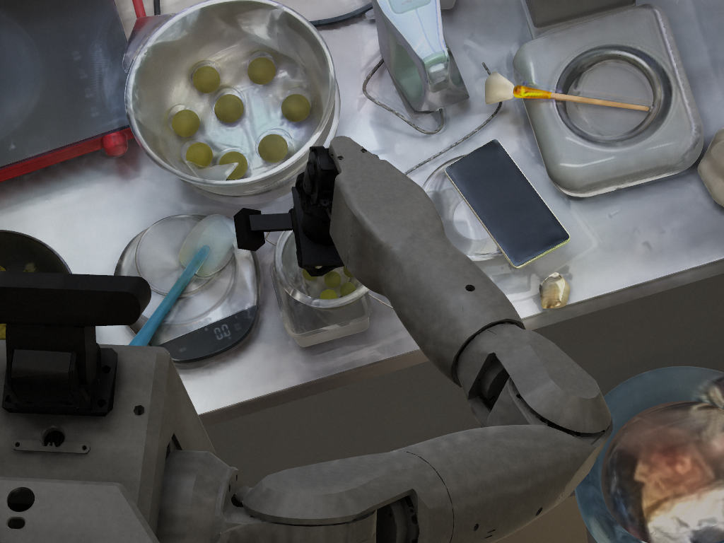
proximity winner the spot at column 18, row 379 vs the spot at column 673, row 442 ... The spot at column 18, row 379.
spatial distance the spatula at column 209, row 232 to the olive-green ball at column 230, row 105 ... 0.5ft.
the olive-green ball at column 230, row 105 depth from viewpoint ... 11.1ft.
